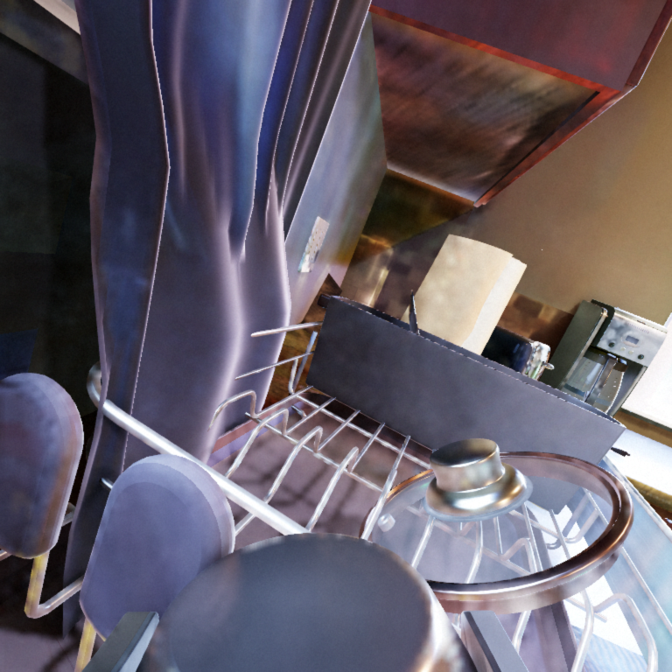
### How far must the end effector travel sideways and vertically to aim directly at the cutlery box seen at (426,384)?
99 mm to the right, 17 mm up

### how far in front of the tool tip is the cutlery box, along the approach
~307 mm

